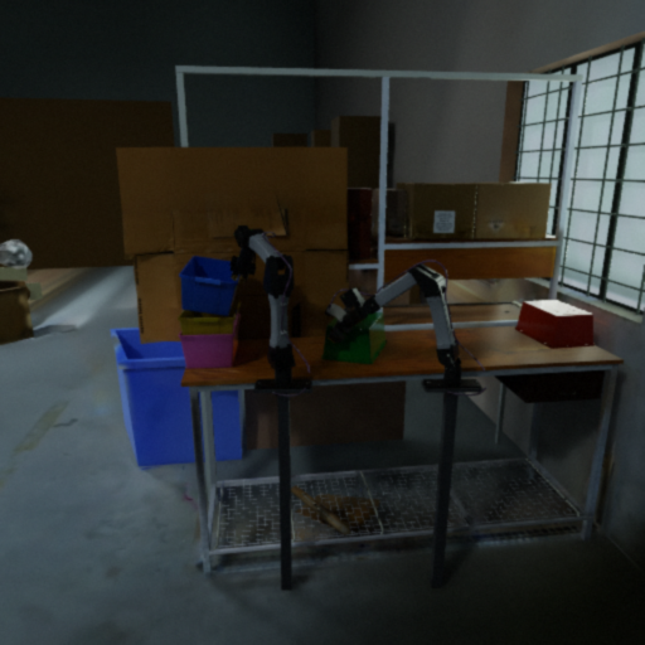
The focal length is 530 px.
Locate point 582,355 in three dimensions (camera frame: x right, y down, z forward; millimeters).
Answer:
(1108, 142, 2240)

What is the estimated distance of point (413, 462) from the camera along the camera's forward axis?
311.6 centimetres

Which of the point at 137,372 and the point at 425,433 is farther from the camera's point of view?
the point at 425,433

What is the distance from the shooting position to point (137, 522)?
2.60m

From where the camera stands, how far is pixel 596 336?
2.50 m

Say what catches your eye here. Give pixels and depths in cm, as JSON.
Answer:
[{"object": "red plastic bin", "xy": [544, 328], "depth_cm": 238.5}, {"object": "pink plastic bin", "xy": [221, 349], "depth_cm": 208.5}, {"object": "wire shelf", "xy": [397, 470], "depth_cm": 281.4}, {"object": "blue plastic bin", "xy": [217, 290], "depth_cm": 201.2}, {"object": "carton", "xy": [514, 200], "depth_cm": 247.8}]

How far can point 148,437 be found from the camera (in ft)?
9.91

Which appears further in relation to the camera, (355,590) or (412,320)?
(412,320)

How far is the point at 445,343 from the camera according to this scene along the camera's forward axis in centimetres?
187.8

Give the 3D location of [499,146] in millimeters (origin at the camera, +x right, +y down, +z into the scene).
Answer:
(1135, -1127, 3372)

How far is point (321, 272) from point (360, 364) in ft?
1.70

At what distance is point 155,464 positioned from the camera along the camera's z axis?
3.09 metres

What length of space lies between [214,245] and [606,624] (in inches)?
86.24

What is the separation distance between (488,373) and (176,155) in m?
1.59

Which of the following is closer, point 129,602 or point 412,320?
point 129,602

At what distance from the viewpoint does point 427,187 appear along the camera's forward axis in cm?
240.6

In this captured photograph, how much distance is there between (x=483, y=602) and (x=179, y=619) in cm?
120.0

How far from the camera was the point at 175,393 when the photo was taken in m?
2.94
